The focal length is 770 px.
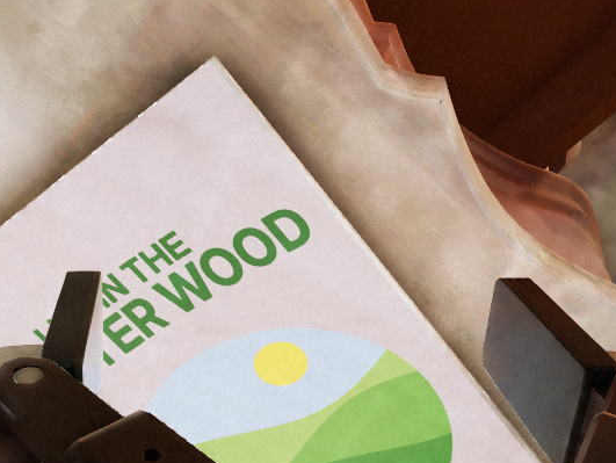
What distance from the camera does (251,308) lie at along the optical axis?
28.3 centimetres

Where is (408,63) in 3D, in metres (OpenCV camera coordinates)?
(0.046, -0.078, 0.368)

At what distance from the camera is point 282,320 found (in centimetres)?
28.6

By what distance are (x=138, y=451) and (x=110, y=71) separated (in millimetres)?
195

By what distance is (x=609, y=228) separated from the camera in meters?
0.769

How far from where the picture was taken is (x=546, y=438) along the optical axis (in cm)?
14.6

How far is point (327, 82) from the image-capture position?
0.262 metres

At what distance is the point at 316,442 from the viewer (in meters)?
0.315

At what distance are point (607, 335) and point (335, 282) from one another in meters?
0.105

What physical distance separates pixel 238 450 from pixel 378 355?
7.1 cm

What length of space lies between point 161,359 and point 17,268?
0.064 m

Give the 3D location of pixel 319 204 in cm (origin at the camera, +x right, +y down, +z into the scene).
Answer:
(0.3, -0.9, 26.6)

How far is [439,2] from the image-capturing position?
46.9cm

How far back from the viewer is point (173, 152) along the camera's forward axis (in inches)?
9.91

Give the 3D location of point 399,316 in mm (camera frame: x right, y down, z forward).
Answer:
(32, 31, 290)

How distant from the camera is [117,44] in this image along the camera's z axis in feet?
0.839
